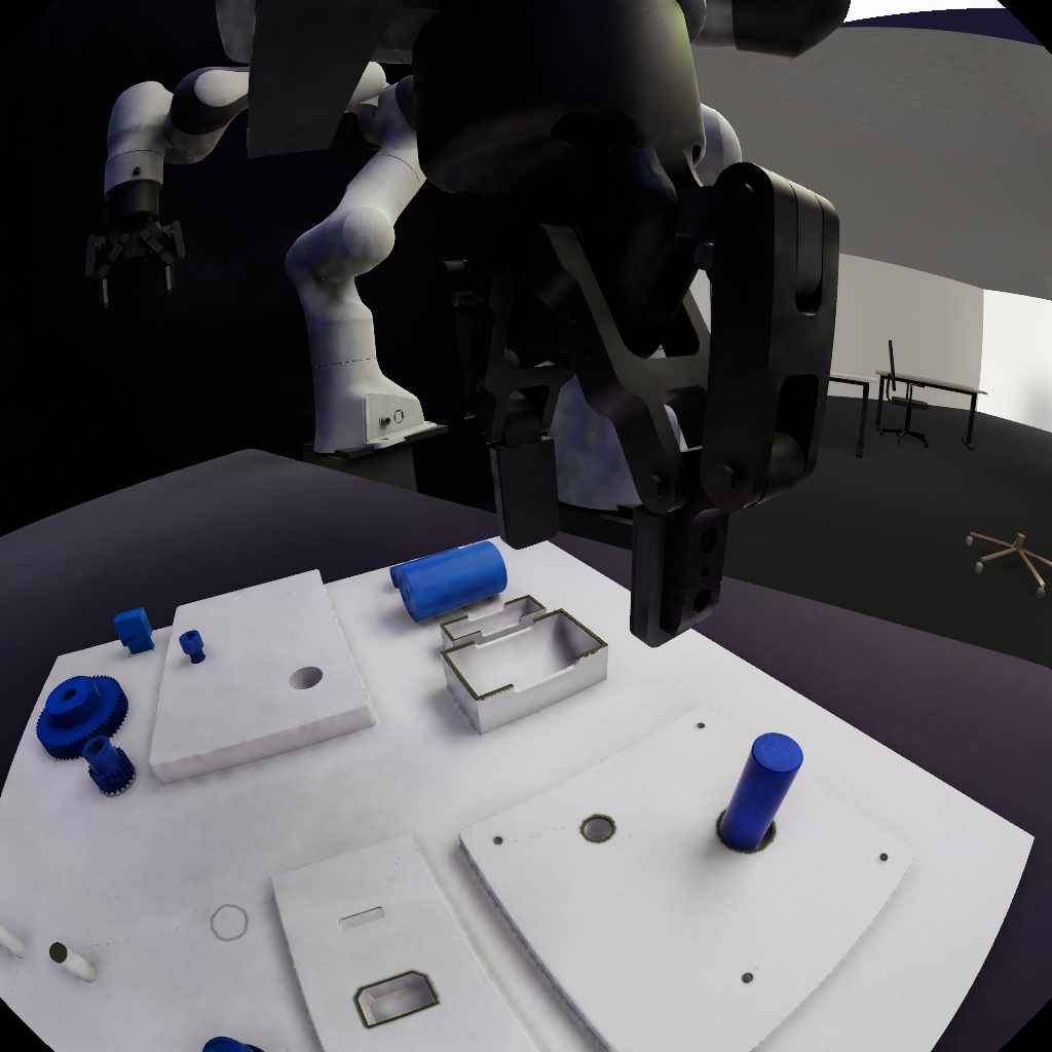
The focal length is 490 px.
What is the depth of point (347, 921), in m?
0.10
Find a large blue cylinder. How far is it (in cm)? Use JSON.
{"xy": [473, 564], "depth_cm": 27.4}
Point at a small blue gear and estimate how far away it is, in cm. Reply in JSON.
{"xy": [109, 780], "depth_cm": 13.6}
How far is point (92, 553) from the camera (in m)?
0.41
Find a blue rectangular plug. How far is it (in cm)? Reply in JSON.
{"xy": [133, 630], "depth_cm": 22.8}
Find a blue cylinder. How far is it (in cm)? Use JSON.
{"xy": [761, 803], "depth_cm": 11.0}
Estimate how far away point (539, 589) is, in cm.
30.1
